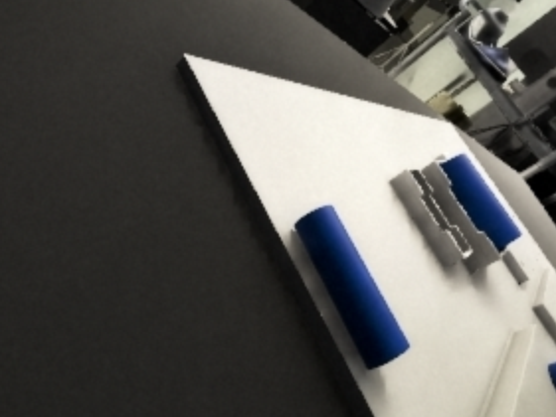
1. What's the z-distance of the blue cylinder seen at <353, 275> from the camera? Report lengths in centimeters.
12.9
2. The blue cylinder seen at <353, 275> from pixel <167, 240>, distance? Report lengths in centimeters.
5.5
3. Let me know the depth of pixel <167, 240>. Report lengths in centimeters.
11.4
4. Which of pixel <2, 70> and pixel <495, 257> is the camera farther from?
pixel <495, 257>
5. How far back from the lens is pixel <337, 289>? Report lengths in centimeters.
13.0
6. Measure pixel <6, 68> to pixel <527, 42>, straight line. Report lengths in centimeters.
164.0
7. dist pixel <495, 257> to pixel <2, 70>? Report lengths in centimeters.
23.1
8. Tell me the distance from the viewpoint to pixel <527, 42>. Report lengths in centimeters.
133.7
